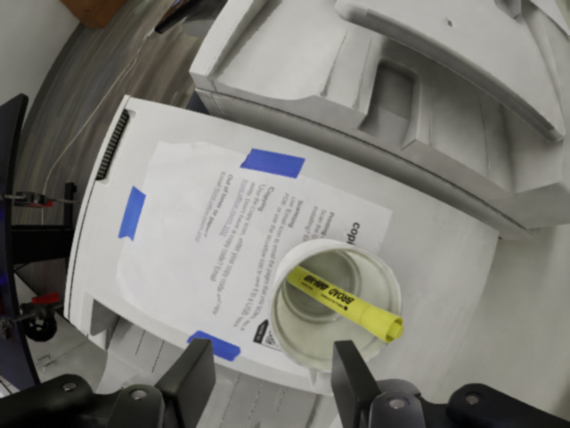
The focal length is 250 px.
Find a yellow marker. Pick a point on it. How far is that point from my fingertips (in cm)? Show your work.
Where the fingertips would meet: pixel (273, 362), depth ≈ 8.9 cm
Yellow marker: pixel (346, 307), depth ≈ 16.5 cm
Forward = object depth - fingertip depth = 16.5 - 8.9 = 7.6 cm
Right of the fingertips ≈ 4.7 cm
Down from the fingertips ≈ 0.6 cm
Total distance = √(forward² + right² + down²) = √(7.6² + 4.7² + 0.6²) = 9.0 cm
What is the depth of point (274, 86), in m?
0.23
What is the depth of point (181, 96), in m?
1.29
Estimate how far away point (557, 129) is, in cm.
12.2
